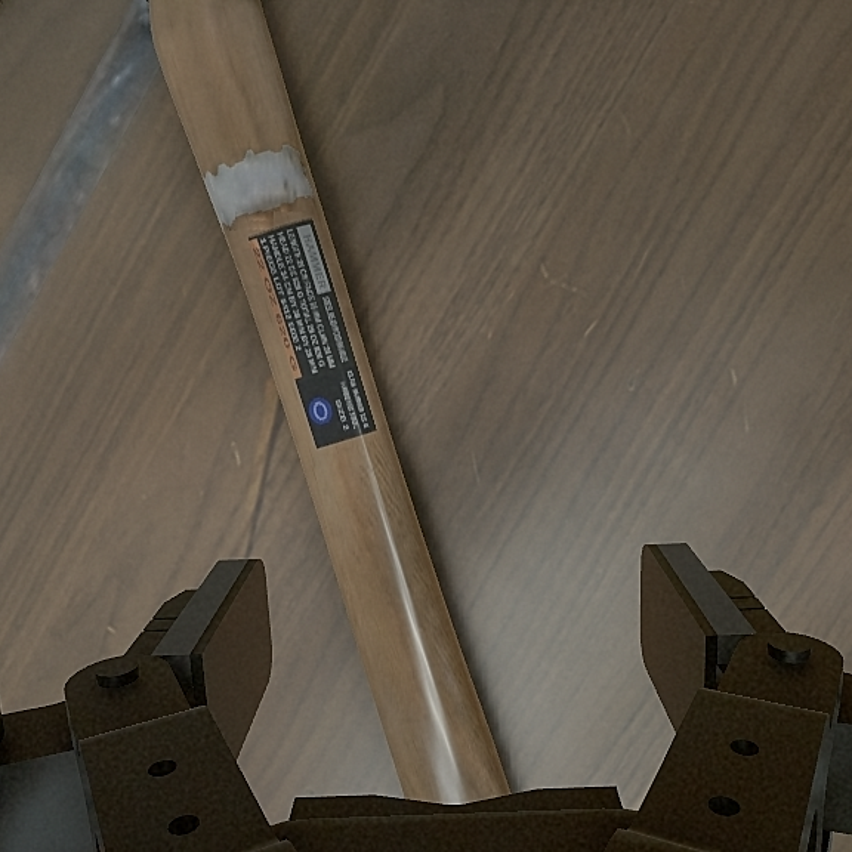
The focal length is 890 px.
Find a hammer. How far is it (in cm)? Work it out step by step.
Position in the image: (414, 694)
Edges: (284, 411), (374, 383)
Apparent size = √((374 − 284)² + (411 − 383)²) = 94 px
Real size ≈ 3.2 cm
Distance from the camera = focal length × real size ÷ apparent size = 890 × 3.2 ÷ 94 = 30.3 cm
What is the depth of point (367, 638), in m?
0.305
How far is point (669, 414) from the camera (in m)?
0.319
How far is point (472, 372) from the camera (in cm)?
32.3
